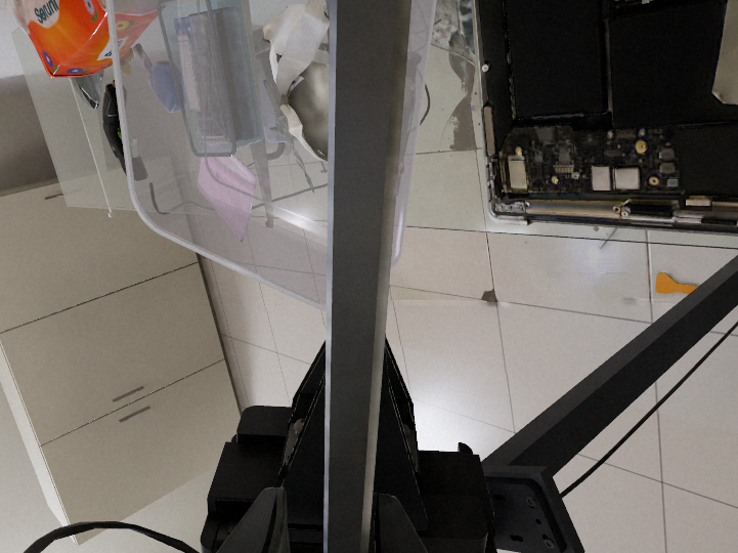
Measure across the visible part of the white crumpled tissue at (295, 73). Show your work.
Real span ≈ 10.8 cm
Opposite edges: (295, 137), (296, 4)
Apparent span = √((296 - 295)² + (137 - 4)²) = 133 px
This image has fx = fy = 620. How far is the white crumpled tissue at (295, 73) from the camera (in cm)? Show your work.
Depth = focal length × real span / apparent span = 620 × 10.8 / 133 = 50.3 cm
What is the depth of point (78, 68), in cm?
84.6
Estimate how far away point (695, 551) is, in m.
1.437
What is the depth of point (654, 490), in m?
1.467
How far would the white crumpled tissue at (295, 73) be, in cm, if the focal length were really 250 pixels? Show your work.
Depth = focal length × real span / apparent span = 250 × 10.8 / 133 = 20.3 cm
